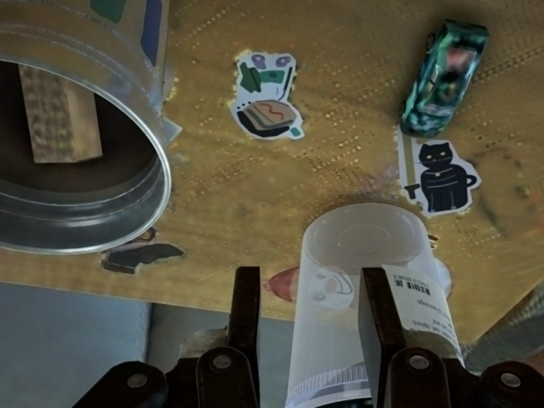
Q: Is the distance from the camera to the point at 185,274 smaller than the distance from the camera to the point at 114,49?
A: no
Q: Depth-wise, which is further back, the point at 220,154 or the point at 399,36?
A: point at 220,154
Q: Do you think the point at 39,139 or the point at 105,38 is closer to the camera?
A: point at 105,38
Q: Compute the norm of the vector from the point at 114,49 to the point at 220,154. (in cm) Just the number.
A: 17.4
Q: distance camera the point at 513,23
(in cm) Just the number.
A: 30.0
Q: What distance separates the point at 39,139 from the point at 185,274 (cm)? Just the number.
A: 24.3
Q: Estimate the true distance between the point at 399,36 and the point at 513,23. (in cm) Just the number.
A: 5.5
